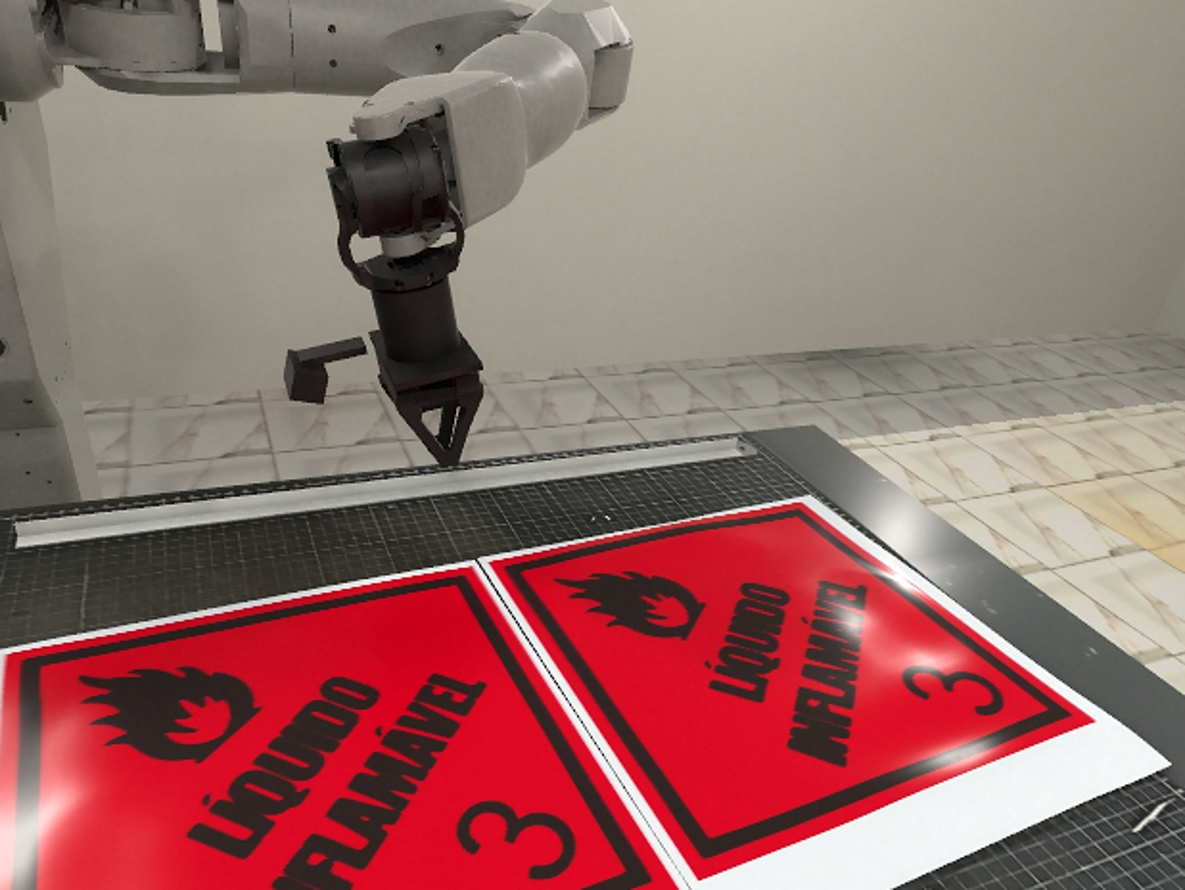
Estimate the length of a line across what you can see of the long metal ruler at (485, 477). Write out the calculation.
Actual span ≈ 61.0 cm
Edges: (17, 536), (747, 445)
Span in the image = √((747 − 17)² + (536 − 445)²) = 736 px
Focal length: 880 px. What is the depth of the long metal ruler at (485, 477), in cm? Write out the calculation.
Depth = focal length × actual span / span in the image = 880 × 61.0 / 736 = 72.9 cm
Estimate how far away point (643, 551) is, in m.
0.676
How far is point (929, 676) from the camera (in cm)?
57.9
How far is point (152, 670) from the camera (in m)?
0.522
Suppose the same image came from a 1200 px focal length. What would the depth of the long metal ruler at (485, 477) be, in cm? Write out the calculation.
Depth = focal length × actual span / span in the image = 1200 × 61.0 / 736 = 99.5 cm
